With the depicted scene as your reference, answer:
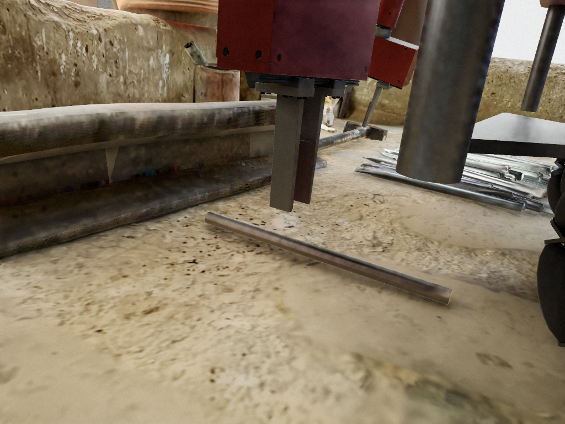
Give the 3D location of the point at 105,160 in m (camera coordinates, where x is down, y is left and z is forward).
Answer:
(-0.051, 0.175, 0.416)

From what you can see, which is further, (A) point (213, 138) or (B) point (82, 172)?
(A) point (213, 138)

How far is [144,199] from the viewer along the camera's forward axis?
16.83 inches

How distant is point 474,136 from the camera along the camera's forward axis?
24.1 centimetres

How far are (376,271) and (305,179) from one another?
0.098 m

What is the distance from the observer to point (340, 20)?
1.030 ft

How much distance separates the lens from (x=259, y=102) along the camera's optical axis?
58.2 centimetres

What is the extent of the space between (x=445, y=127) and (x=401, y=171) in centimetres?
1.8

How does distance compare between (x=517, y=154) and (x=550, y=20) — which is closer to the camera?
(x=517, y=154)

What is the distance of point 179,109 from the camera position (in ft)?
1.503

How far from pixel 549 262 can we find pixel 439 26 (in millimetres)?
180

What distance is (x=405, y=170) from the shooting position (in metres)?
0.128

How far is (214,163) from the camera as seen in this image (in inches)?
21.18

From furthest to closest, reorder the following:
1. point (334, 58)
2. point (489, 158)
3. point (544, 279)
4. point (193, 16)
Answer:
1. point (193, 16)
2. point (489, 158)
3. point (334, 58)
4. point (544, 279)

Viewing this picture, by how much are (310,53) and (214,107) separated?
0.767 feet

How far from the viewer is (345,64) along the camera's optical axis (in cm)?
34.0

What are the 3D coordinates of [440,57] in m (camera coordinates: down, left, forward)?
(-0.042, -0.043, 0.114)

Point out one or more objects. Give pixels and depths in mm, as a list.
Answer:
- silver metal rod [382, 275]: 329 mm
